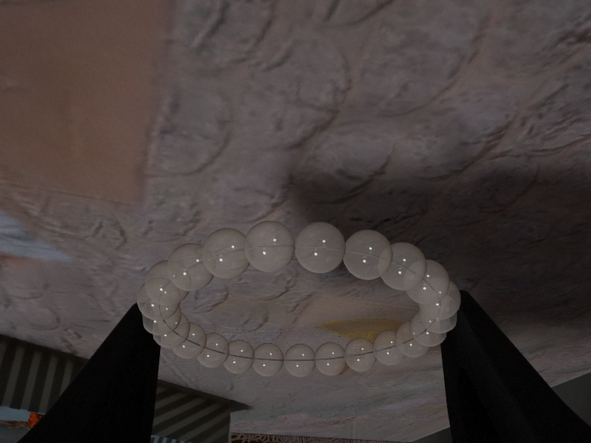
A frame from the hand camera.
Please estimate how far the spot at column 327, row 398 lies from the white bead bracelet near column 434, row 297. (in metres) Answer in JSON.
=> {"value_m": 0.372}
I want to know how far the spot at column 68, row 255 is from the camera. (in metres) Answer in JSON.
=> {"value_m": 0.228}
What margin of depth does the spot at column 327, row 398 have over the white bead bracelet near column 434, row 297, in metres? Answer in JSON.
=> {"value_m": 0.348}
